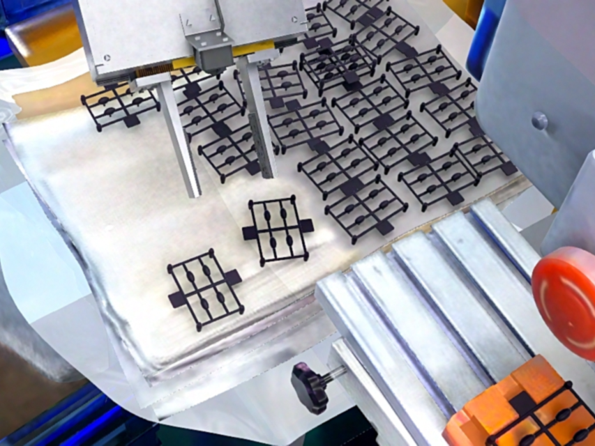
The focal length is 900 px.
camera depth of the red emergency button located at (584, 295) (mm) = 278
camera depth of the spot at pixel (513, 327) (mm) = 588
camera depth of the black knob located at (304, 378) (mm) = 570
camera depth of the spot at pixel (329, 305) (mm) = 592
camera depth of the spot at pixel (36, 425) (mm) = 1013
